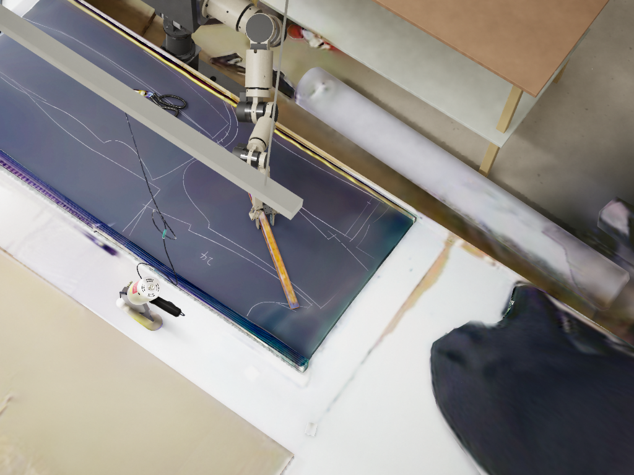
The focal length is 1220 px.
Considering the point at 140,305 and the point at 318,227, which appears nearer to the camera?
the point at 140,305

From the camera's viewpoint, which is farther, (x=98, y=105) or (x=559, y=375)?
(x=98, y=105)

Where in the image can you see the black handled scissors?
(147, 93)

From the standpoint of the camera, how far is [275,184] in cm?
306.3

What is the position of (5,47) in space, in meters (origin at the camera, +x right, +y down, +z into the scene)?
(-1.206, -0.734, 4.713)

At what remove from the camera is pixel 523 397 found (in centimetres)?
412.5

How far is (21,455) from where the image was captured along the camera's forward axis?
3942mm

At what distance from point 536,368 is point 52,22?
2.298 m

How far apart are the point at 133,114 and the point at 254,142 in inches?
43.49

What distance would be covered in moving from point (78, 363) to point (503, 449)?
1459mm

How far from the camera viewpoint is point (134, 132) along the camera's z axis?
4582mm

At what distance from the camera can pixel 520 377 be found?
4.153 metres

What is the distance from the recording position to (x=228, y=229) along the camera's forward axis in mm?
4418

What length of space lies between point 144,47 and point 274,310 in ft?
4.028

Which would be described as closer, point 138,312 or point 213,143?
point 213,143

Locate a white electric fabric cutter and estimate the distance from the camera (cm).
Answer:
(150, 286), 403.5 cm

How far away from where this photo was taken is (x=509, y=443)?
13.367 ft

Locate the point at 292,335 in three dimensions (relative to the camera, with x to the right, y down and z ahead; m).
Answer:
(-0.085, 0.341, 4.237)

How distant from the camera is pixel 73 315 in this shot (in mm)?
4201
